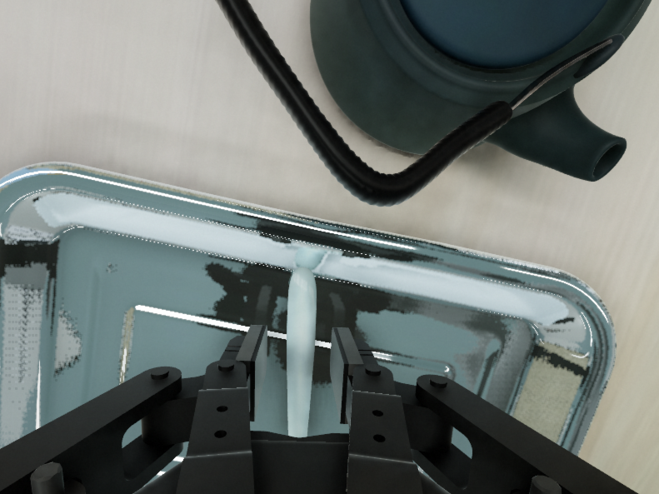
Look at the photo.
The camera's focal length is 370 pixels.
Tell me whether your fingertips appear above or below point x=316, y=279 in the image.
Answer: Below
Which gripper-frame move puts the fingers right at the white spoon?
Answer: 3 mm to the right, 24 mm up, 6 mm forward
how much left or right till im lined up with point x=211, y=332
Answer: 39 mm to the left
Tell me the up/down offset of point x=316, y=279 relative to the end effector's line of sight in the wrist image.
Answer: 29 mm up
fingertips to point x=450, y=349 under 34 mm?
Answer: No
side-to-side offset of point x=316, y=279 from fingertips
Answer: 7 mm to the right
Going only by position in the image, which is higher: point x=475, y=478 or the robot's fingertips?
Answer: The robot's fingertips
